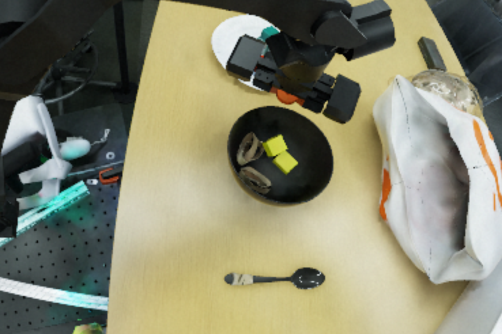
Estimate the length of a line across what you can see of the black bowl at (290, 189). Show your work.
Physical size: about 17.0 cm
Edge pixels: (227, 156), (333, 156)
Size in the image = 333 - 227 = 106 px
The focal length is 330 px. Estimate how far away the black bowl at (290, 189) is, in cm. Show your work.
Distance = focal length * physical size / size in the image = 330 * 17.0 / 106 = 52.9 cm
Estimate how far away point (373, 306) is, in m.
0.481
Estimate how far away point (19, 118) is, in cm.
45.8
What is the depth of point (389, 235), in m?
0.547
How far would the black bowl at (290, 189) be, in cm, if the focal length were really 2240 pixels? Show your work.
Distance = focal length * physical size / size in the image = 2240 * 17.0 / 106 = 359.2 cm
